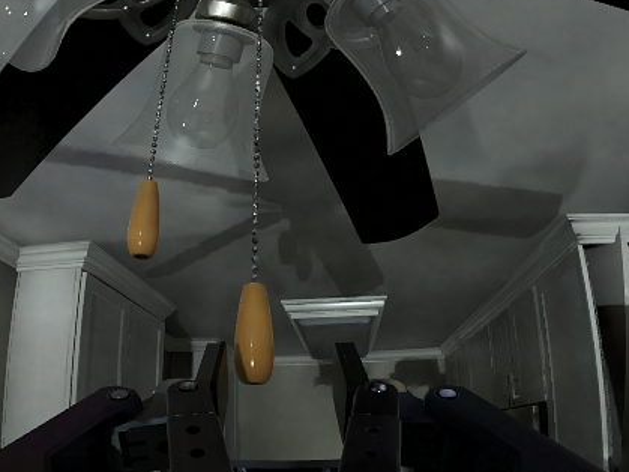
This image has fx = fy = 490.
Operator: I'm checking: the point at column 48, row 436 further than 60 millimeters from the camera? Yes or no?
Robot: Yes.
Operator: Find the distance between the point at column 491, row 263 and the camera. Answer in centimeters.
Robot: 193.7 centimeters.
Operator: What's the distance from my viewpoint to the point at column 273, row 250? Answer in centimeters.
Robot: 173.7 centimeters.
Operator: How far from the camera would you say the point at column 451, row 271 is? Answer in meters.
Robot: 2.013 meters.
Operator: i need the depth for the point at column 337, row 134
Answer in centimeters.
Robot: 59.7 centimeters.
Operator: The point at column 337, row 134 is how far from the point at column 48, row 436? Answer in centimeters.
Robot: 54.2 centimeters.
